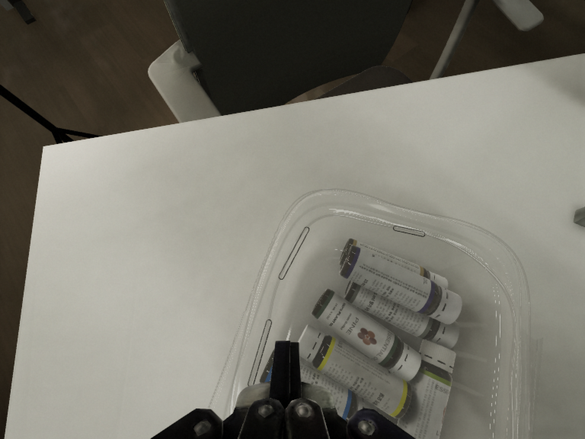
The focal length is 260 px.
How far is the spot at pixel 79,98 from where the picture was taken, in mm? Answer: ~1230 millimeters
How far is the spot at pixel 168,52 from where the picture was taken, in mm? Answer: ~369 millimeters
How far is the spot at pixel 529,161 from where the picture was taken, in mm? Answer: ~251 millimeters
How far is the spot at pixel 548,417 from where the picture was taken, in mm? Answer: ~185 millimeters
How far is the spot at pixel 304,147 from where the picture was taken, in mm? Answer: ~261 millimeters
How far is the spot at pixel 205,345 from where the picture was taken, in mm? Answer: ~204 millimeters
